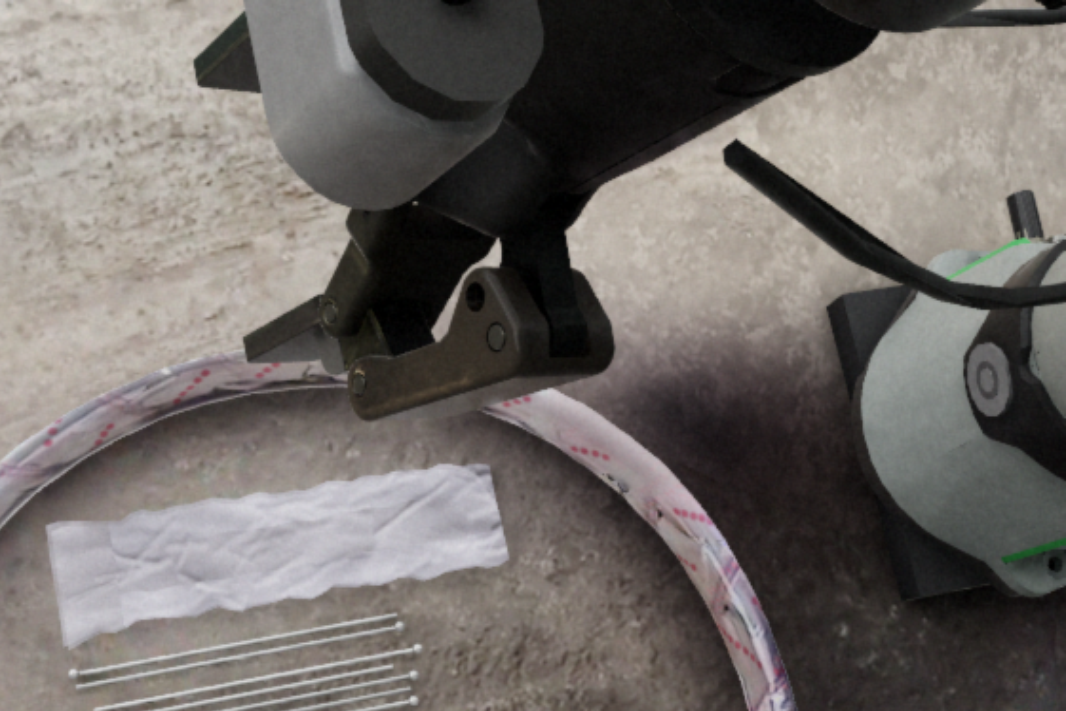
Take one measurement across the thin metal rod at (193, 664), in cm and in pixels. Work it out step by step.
Real span ≈ 16.1 cm
Endpoints: (76, 686), (404, 625)
Span in pixels = sqrt((404 - 76)^2 + (686 - 625)^2) = 334 px
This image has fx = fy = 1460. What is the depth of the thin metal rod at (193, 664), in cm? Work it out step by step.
Distance = focal length * real span / span in pixels = 1460 * 16.1 / 334 = 70.4 cm
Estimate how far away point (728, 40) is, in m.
0.232
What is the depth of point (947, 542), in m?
0.752
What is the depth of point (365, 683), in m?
0.722
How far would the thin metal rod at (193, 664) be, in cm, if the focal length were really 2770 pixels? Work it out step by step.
Distance = focal length * real span / span in pixels = 2770 * 16.1 / 334 = 133.5 cm
